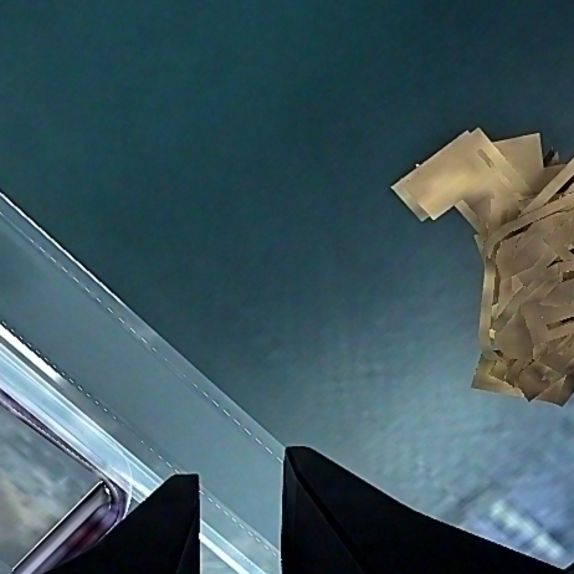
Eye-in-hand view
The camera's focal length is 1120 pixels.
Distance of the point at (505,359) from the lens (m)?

0.185 m

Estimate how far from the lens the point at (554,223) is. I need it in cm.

17.1 cm

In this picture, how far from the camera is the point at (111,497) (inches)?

7.1 in

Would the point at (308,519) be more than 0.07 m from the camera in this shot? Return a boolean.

True

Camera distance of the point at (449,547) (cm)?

7.4 cm

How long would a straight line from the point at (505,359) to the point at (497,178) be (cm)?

3.1 cm

